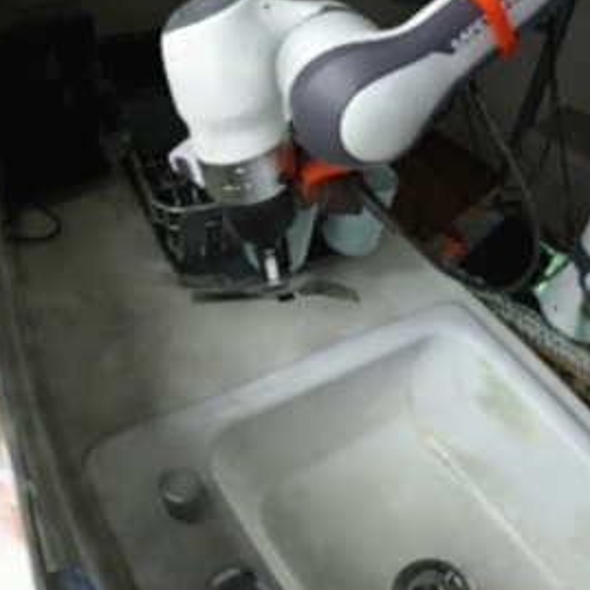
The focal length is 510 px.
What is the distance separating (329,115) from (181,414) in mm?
367

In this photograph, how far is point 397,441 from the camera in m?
0.760

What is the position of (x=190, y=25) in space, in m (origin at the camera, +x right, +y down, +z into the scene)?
(-0.080, -0.193, 0.331)

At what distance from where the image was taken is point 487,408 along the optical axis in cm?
67.0

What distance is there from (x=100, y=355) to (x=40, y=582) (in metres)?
0.471

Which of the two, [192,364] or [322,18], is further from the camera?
[192,364]

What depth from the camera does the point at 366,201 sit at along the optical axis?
0.422 m

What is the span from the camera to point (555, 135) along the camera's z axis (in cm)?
95.5

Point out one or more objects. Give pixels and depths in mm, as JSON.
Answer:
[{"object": "dish rack", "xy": [186, 223], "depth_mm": 620}]

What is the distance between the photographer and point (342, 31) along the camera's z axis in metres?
0.329

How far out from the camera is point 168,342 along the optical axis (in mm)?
642

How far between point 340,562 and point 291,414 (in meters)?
0.221

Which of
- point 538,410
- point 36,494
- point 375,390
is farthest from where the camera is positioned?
point 375,390

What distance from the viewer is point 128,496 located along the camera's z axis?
46.9 centimetres

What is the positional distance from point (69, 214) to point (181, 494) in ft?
1.908

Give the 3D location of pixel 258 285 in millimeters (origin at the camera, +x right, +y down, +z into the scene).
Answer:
(-52, -14, 734)

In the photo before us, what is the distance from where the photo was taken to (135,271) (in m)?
0.733

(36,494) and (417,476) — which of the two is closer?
(36,494)
